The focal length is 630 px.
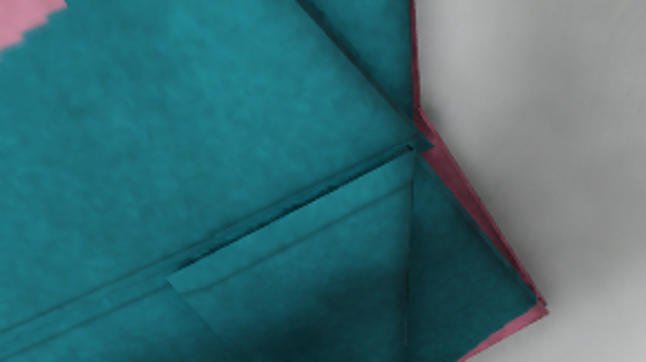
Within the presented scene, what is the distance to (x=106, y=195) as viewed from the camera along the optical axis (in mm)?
122

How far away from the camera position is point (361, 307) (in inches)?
5.84

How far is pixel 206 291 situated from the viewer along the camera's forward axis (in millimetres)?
134

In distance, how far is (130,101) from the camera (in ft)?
0.376

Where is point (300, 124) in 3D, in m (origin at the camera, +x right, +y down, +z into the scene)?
(-0.004, -0.011, 0.125)

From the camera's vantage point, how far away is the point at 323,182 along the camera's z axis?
0.133 metres

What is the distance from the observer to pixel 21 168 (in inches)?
4.54

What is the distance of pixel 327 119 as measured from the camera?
126 millimetres

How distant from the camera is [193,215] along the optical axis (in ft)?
0.421

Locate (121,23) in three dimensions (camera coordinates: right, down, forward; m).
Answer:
(-0.032, -0.025, 0.108)

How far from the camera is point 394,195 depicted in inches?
5.22

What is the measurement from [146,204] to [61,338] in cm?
3.7

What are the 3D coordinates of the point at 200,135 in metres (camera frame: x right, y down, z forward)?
(-0.023, -0.008, 0.121)
